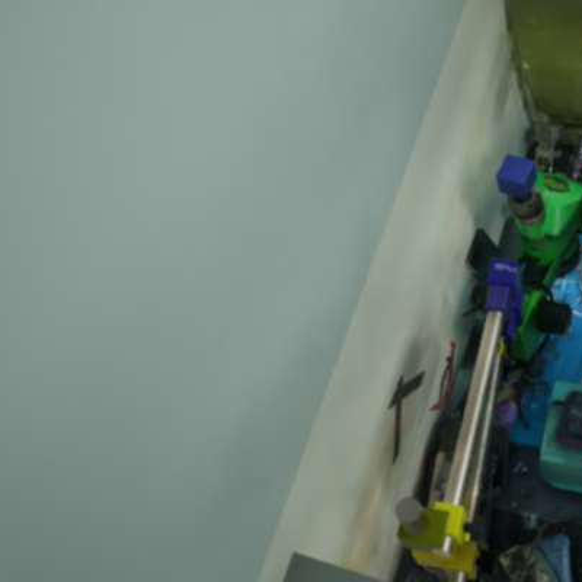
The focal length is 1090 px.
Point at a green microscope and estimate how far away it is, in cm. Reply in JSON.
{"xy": [536, 186], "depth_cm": 157.7}
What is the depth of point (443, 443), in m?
1.656
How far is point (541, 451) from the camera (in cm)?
158.6
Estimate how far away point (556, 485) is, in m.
1.626
